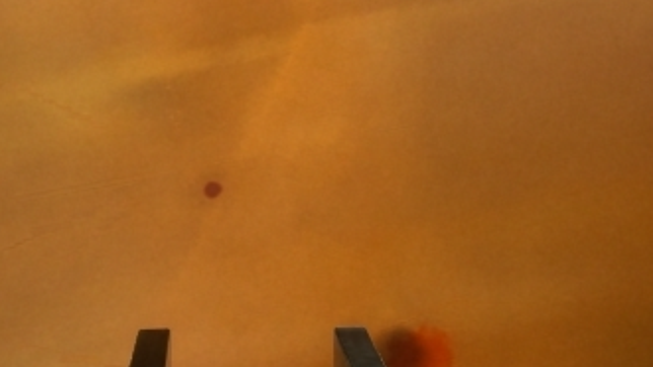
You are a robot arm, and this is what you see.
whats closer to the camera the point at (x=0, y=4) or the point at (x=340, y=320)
point at (x=0, y=4)
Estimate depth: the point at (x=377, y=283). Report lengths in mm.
326
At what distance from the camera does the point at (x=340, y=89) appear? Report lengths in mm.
306
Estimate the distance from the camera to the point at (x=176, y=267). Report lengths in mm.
314
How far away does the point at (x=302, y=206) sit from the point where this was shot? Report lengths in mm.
314
